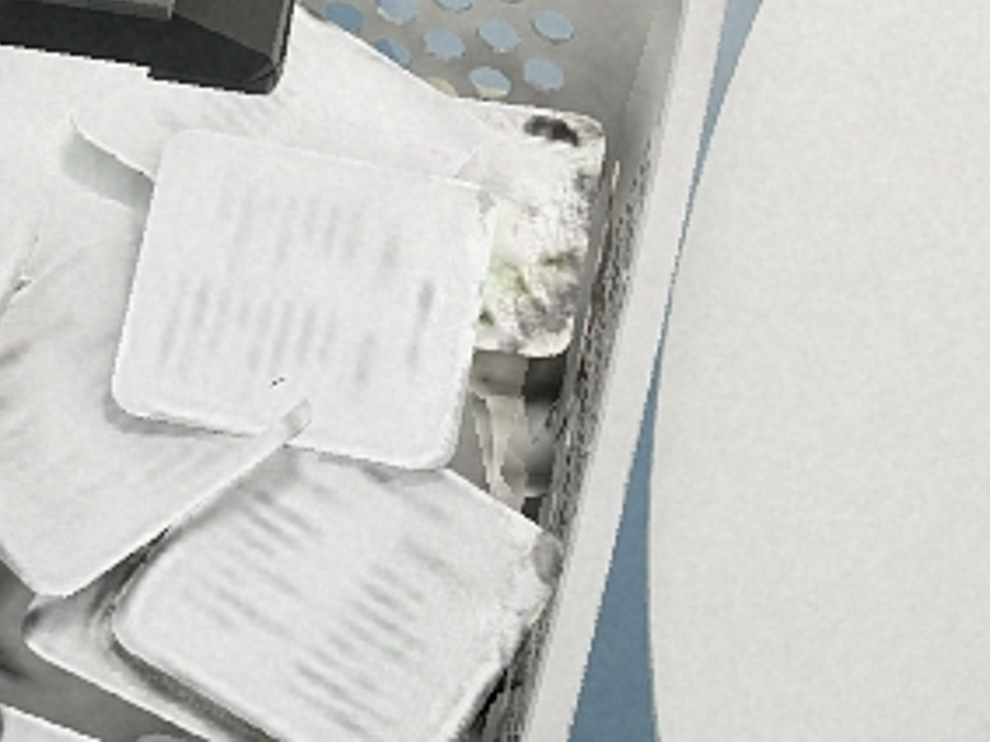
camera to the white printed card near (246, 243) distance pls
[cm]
Approx. 116.8 cm
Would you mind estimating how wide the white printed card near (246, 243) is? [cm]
Approx. 6.4 cm
